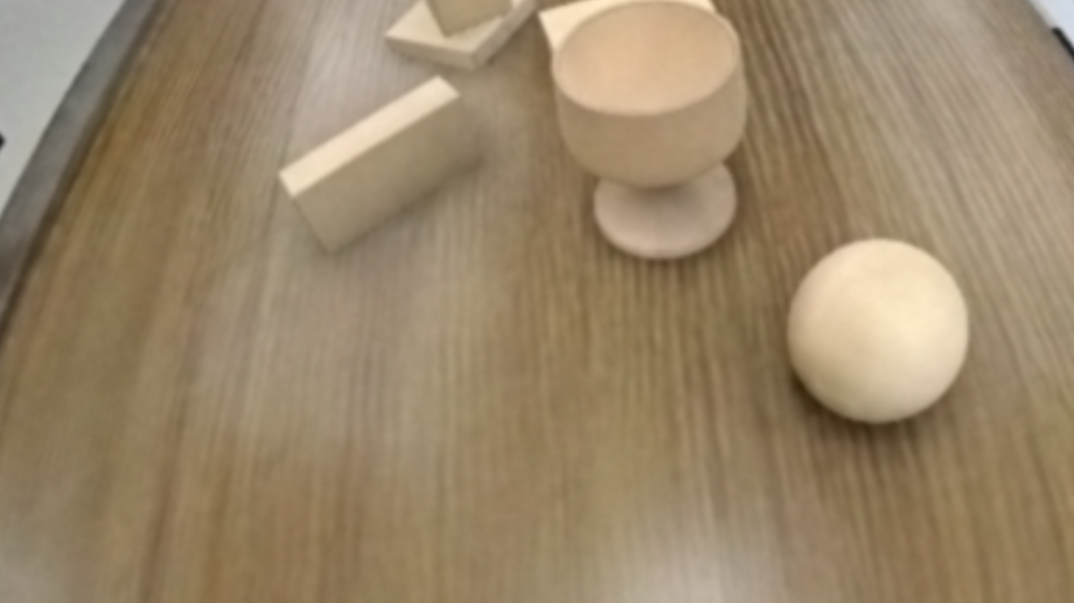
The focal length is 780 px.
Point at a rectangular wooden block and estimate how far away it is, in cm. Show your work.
Position in the image: (427, 158)
Endpoints: (301, 215), (465, 112)
Span in the image = sqrt((465 - 301)^2 + (215 - 112)^2) = 194 px
Actual span ≈ 6.0 cm
Depth = focal length * actual span / span in the image = 780 * 6.0 / 194 = 24.1 cm
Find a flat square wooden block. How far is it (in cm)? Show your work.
Position in the image: (422, 32)
Endpoints: (389, 44), (521, 23)
Span in the image = sqrt((521 - 389)^2 + (44 - 23)^2) = 134 px
Actual span ≈ 5.4 cm
Depth = focal length * actual span / span in the image = 780 * 5.4 / 134 = 31.4 cm
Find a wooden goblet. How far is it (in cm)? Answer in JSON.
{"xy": [665, 65], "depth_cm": 21.2}
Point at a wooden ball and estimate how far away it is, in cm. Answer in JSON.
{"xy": [851, 329], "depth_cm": 15.0}
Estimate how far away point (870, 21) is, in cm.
26.9
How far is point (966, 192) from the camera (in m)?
0.212
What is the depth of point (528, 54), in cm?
28.8
